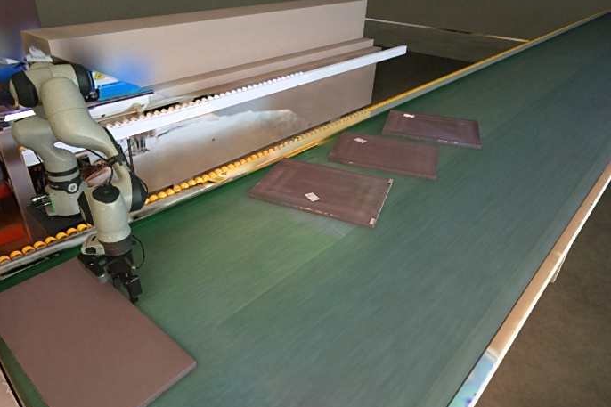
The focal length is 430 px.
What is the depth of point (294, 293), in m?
1.305
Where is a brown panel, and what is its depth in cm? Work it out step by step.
Pixel: (364, 204)
Edges: (265, 174), (382, 204)
Span in the image = sqrt((382 - 265)^2 + (204 - 174)^2) = 121 px
Real span ≈ 52.9 cm
Depth = focal length * real span / span in the image = 430 * 52.9 / 121 = 188.0 cm
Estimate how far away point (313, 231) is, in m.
1.585
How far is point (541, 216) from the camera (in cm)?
169.6
